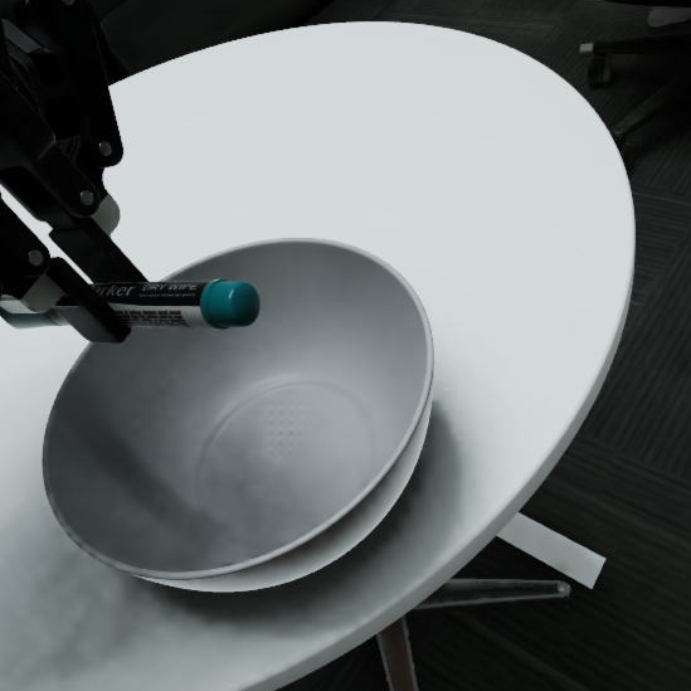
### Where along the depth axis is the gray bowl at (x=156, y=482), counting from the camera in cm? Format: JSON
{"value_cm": 33.8}

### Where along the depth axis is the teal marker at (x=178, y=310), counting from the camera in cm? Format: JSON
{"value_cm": 22.6}

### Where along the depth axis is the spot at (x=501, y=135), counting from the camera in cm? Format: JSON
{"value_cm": 46.6}

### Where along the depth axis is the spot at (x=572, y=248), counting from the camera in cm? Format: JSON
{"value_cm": 38.3}

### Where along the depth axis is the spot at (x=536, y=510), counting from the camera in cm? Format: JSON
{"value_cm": 106.3}

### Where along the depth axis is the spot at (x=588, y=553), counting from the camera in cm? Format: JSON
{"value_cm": 100.0}

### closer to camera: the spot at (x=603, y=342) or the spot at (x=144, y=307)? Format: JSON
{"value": "spot at (x=144, y=307)"}

